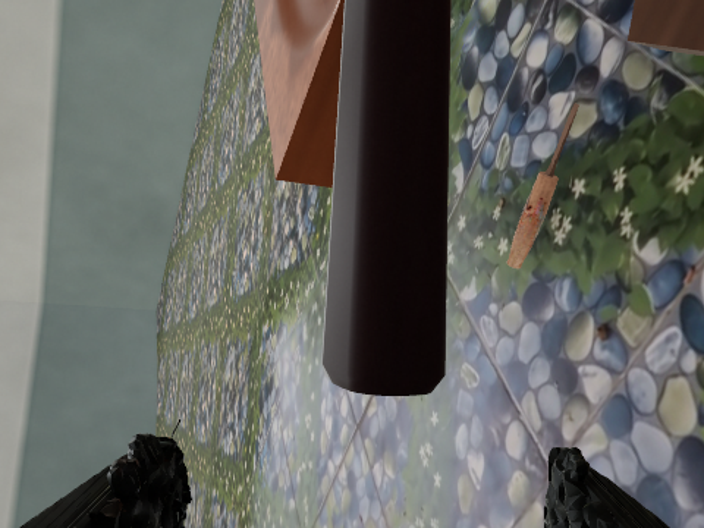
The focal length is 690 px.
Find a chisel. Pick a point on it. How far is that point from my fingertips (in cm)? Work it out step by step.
Where the fingertips would meet: at (361, 481), depth ~ 9.7 cm
Chisel: at (533, 207), depth ~ 77.9 cm
Ahead = object depth - fingertip depth = 77.9 - 9.7 = 68.2 cm
Right of the fingertips ~ 20.3 cm
Down from the fingertips ~ -9.4 cm
Straight-line distance = sqrt(ahead**2 + right**2 + down**2) = sqrt(68.2**2 + 20.3**2 + (-9.4)**2) = 71.8 cm
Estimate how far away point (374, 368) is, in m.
0.106
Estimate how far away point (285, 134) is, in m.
0.197
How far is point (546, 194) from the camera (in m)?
0.771
